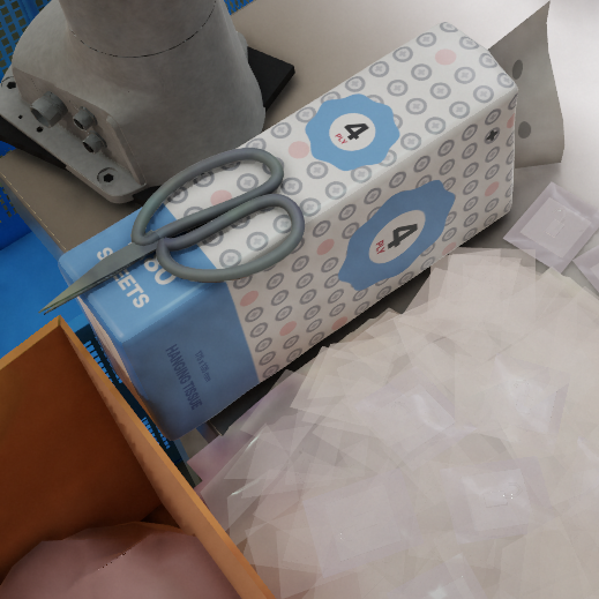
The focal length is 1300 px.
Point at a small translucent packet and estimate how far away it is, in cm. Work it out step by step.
Location: (552, 237)
Endpoints: (531, 206), (581, 247)
Size in the image = sqrt((581 - 531)**2 + (247 - 206)**2) = 65 px
True size ~ 5.3 cm
Depth = focal length * true size / size in the image = 1300 * 5.3 / 65 = 106.0 cm
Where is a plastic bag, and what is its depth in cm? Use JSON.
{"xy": [510, 524], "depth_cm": 82.3}
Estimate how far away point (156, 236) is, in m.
0.816
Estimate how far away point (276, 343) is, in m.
0.908
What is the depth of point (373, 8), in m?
1.133
